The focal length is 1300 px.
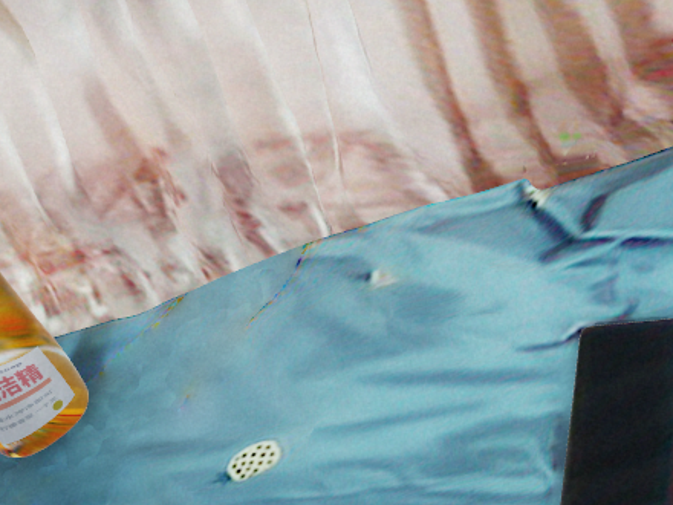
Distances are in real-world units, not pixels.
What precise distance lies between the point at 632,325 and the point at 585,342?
3.4 centimetres

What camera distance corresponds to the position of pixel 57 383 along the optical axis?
0.970m

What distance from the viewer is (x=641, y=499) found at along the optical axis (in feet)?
2.626

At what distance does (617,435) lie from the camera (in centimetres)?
83.9

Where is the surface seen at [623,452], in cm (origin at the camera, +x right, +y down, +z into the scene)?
(18.5, 12.9, 82.9)

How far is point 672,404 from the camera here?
84.3cm

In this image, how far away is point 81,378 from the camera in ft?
3.324

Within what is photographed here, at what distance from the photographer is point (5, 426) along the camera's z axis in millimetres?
960

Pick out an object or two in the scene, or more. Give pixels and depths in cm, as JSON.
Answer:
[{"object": "black rectangular slab", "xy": [623, 401], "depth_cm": 85.6}]

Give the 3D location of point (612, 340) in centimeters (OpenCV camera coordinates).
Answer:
(19.1, 6.1, 89.5)

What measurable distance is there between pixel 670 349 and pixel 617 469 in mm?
101

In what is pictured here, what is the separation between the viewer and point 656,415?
2.758 feet

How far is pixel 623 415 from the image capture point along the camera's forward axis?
849mm
